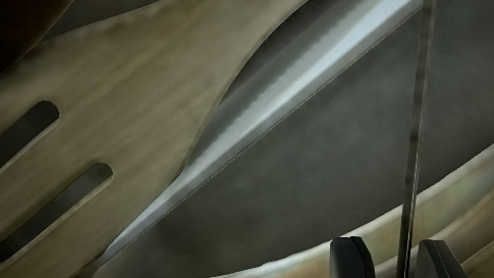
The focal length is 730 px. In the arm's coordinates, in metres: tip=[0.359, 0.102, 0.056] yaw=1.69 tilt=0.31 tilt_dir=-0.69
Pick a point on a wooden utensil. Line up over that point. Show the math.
Wooden utensil: pixel (132, 75)
Going straight down, the gripper lands at: (391, 229)
Gap right in the image: about -0.072 m
Gap up in the image: about 0.031 m
Image right, in the arm's axes = (cos(yaw), sin(yaw)) = (cos(1.69), sin(1.69)) = (-0.119, 0.993)
Image up, in the arm's axes = (-sin(yaw), cos(yaw)) = (-0.993, -0.119)
Move = gap right * image right + gap up * image up = -0.072 * (-0.119, 0.993) + 0.031 * (-0.993, -0.119) = (-0.022, -0.075) m
New position = tip + move = (0.359, 0.102) + (-0.022, -0.075) = (0.337, 0.027) m
Length of the move = sqrt((-0.022)^2 + (-0.075)^2) = 0.078 m
Lined up before moving (within 0.02 m)? 0.078 >= 0.02, so no
